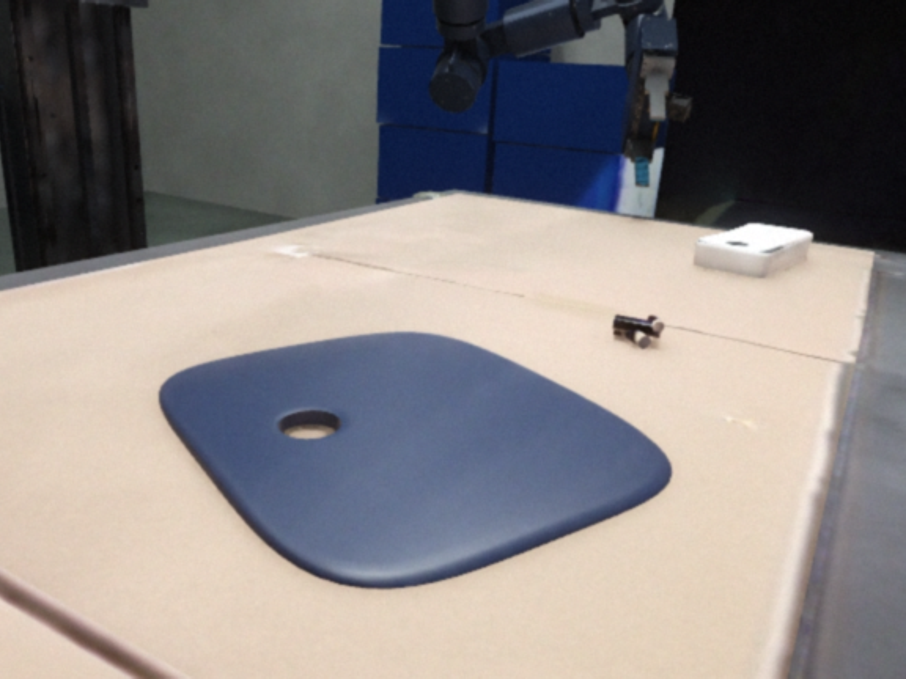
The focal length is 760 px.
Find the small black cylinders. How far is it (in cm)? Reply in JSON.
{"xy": [628, 324], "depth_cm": 53.1}
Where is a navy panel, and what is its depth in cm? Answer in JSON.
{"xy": [548, 467], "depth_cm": 34.0}
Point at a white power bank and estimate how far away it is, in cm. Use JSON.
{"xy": [755, 242], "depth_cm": 75.6}
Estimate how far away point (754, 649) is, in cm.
24.8
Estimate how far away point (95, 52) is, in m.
0.90
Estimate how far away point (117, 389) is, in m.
0.42
